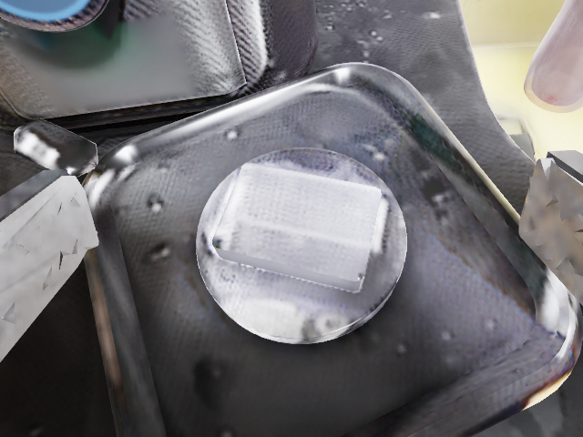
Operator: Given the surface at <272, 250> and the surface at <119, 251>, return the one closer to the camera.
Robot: surface at <272, 250>
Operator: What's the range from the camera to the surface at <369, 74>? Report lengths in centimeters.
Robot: 15.1
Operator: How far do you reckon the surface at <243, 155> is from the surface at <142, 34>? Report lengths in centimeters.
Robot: 5.8
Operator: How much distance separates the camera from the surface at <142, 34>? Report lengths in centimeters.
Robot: 14.5
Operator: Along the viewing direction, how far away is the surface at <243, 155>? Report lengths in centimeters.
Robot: 14.2
